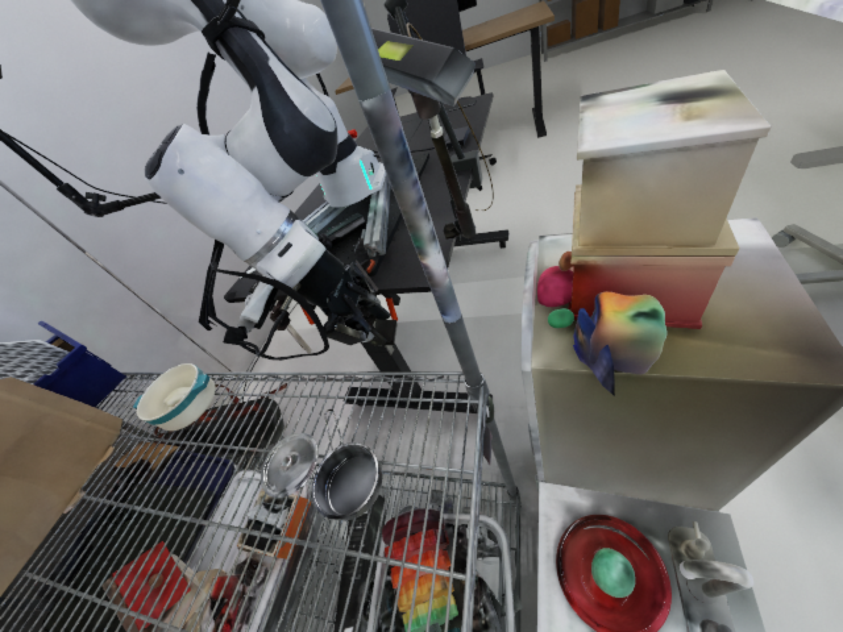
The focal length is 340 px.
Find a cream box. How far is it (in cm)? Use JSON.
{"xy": [656, 152], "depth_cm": 25.7}
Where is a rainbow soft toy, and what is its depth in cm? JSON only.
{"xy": [630, 339], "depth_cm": 30.4}
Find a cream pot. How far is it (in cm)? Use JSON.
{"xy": [190, 408], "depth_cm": 63.9}
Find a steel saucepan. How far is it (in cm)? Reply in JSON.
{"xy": [348, 498], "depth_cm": 47.0}
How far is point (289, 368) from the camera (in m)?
1.76
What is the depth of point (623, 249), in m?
0.32
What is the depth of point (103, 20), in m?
0.37
